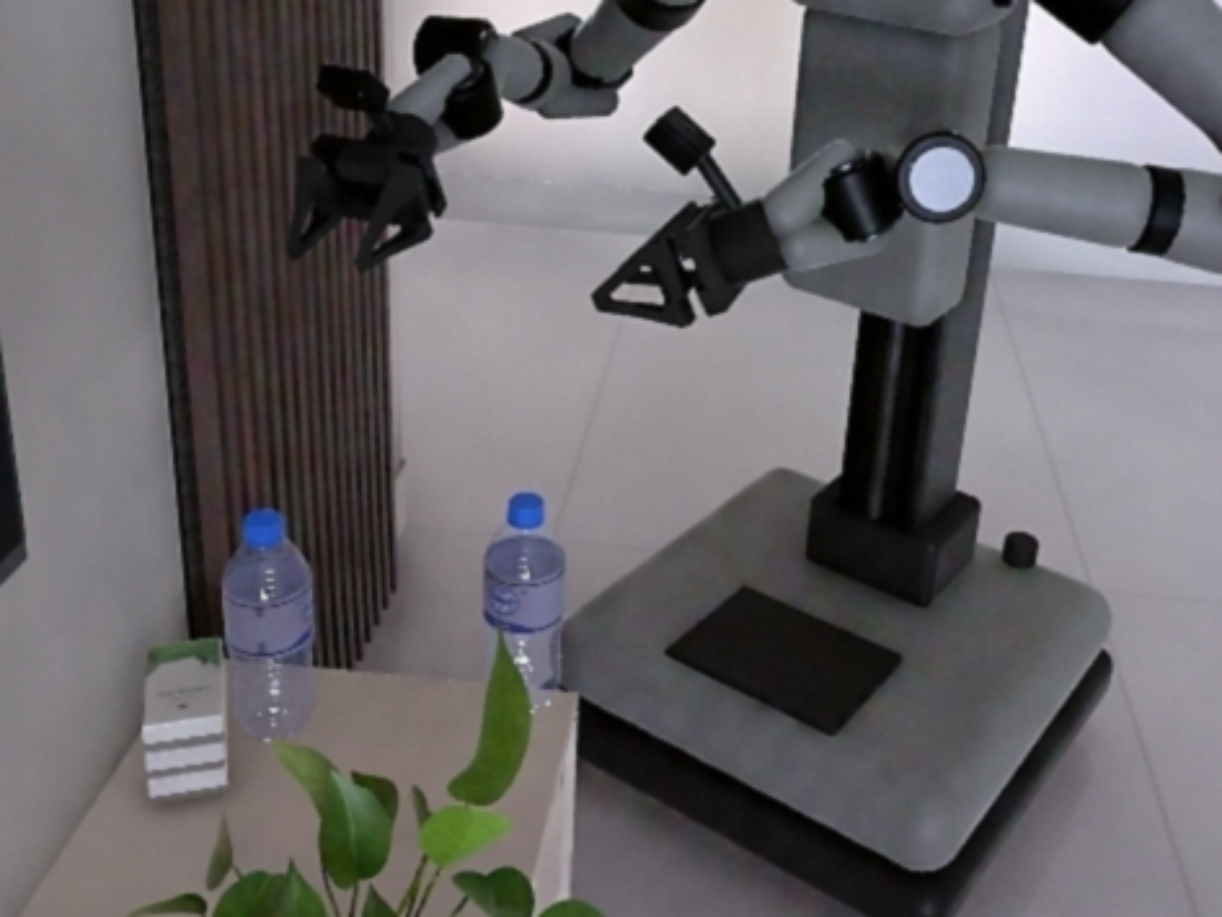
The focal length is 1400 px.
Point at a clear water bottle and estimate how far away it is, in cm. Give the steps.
Position in the image: (257, 659)
Opposite edges: (225, 640), (314, 635)
Apparent size = √((314 − 225)² + (640 − 635)²) = 89 px
Actual size ≈ 6.7 cm
Distance from the camera = focal length × actual size / apparent size = 1400 × 6.7 / 89 = 105.4 cm
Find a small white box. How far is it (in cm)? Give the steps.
Position in the image: (176, 690)
Opposite edges: (145, 694), (224, 694)
Apparent size = 224 − 145 = 79 px
Actual size ≈ 5.9 cm
Distance from the camera = focal length × actual size / apparent size = 1400 × 5.9 / 79 = 104.6 cm
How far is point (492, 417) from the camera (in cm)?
227.2
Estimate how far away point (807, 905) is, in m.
1.39
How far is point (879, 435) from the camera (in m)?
1.49
